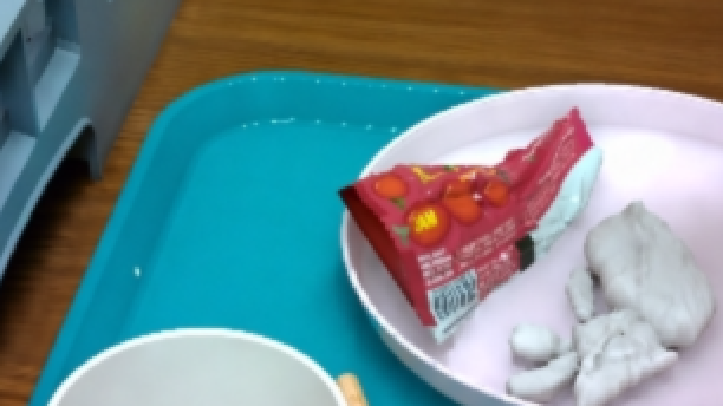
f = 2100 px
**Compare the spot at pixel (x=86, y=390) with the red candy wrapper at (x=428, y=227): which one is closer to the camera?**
The spot at pixel (x=86, y=390)

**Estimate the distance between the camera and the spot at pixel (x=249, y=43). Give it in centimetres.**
84.1 centimetres

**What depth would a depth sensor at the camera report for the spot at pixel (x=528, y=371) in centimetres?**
64.8 centimetres

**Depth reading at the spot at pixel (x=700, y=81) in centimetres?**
82.3 centimetres

